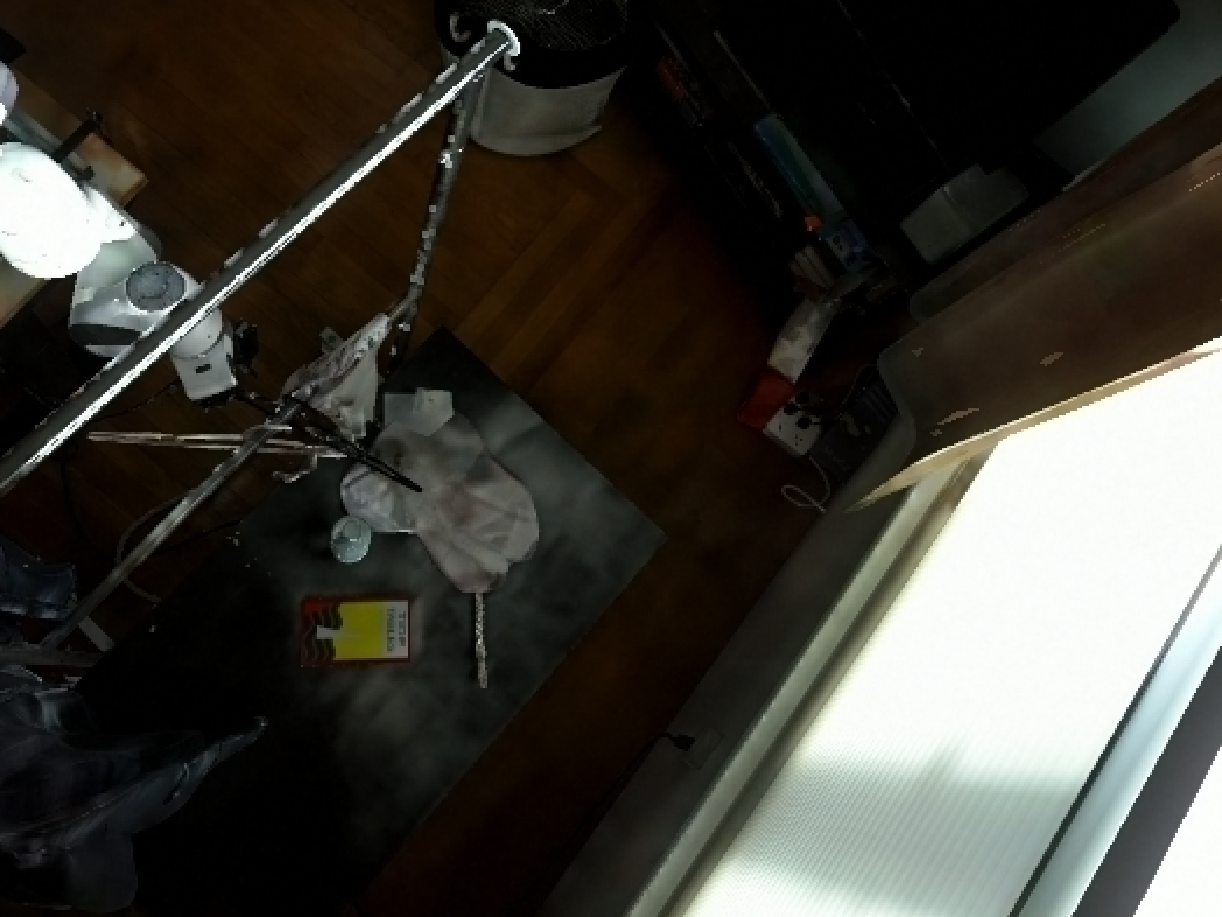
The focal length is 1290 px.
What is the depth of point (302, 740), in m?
2.08
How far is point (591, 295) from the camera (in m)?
2.88
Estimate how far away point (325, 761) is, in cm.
207.3
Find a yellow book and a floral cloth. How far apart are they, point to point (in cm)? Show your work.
Yellow book: pixel (336, 621), depth: about 212.4 cm
Floral cloth: pixel (350, 393), depth: about 198.5 cm
Offset across the image: about 39.4 cm
Depth offset = 212.4 - 198.5 = 13.9 cm
Distance = sqrt(offset across the image^2 + depth offset^2) = sqrt(39.4^2 + 13.9^2) = 41.8 cm
